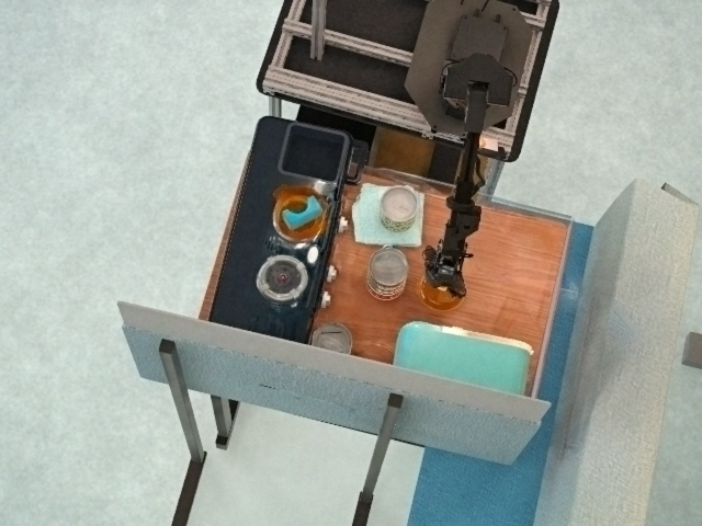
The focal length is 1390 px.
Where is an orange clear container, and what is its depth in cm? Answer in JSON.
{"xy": [284, 196], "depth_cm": 240.1}
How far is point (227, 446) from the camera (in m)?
3.008
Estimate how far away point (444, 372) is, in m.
2.224
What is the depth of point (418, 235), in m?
2.459
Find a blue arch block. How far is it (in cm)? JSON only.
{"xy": [310, 212], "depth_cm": 238.3}
